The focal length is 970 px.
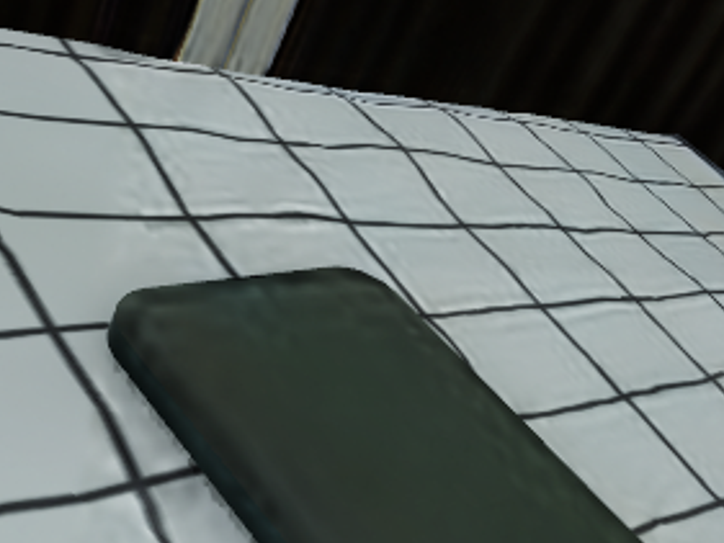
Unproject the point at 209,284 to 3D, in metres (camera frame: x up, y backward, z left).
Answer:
(-0.003, -0.202, 0.030)

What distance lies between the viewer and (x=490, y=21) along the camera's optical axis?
500mm

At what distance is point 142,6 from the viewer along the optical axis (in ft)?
1.689

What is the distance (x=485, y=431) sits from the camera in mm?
200

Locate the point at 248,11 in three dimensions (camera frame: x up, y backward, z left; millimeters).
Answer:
(127, -496, 55)

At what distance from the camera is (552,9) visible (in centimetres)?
49.5

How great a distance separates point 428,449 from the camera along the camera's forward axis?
187 millimetres

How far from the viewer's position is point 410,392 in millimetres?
200

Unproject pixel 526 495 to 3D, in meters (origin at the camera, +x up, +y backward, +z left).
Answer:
(-0.045, -0.187, -0.033)

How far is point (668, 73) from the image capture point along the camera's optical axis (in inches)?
20.09

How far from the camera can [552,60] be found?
0.510 meters

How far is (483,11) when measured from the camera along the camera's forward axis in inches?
19.55

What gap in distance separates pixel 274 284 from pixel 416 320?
0.114ft

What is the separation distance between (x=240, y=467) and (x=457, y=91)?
1.273ft

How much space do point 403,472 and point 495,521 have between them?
2.0 cm
